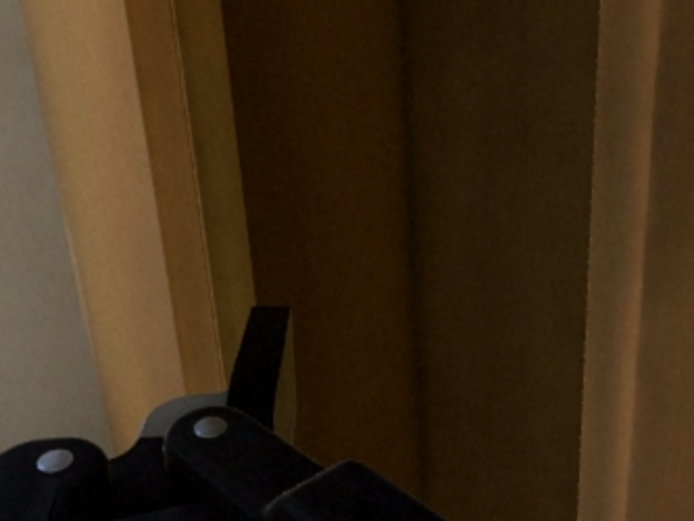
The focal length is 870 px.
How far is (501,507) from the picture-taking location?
649 millimetres

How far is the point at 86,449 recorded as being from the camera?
108 millimetres

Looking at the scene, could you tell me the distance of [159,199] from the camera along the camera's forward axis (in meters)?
0.409

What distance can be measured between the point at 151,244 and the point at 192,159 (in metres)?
0.059

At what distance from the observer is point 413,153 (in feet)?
2.133

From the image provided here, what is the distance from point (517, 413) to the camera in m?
0.596

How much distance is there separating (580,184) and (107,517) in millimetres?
414

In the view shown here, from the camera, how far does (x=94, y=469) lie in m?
0.104

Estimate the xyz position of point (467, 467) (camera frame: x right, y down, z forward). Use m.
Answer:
(0.095, 0.163, 0.685)

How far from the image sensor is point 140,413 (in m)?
0.639

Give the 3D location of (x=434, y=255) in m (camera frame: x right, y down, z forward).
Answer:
(0.066, -0.004, 0.656)

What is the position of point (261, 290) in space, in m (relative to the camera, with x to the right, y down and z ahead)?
(-0.063, 0.022, 0.643)

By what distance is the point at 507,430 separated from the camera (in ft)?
2.015

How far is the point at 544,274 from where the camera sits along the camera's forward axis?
0.529 m
